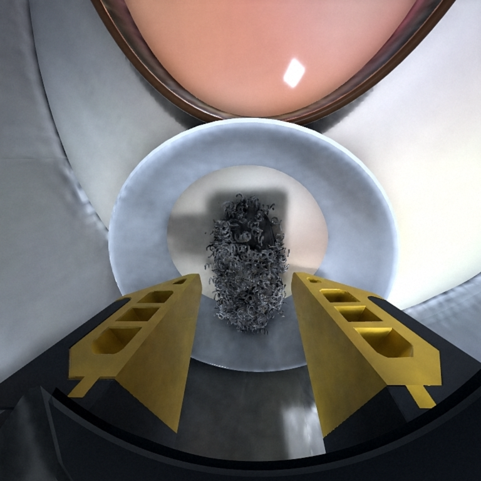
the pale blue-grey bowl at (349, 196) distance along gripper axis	7 millimeters
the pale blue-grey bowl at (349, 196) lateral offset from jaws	right 47 millimeters
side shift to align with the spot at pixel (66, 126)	left 92 millimeters
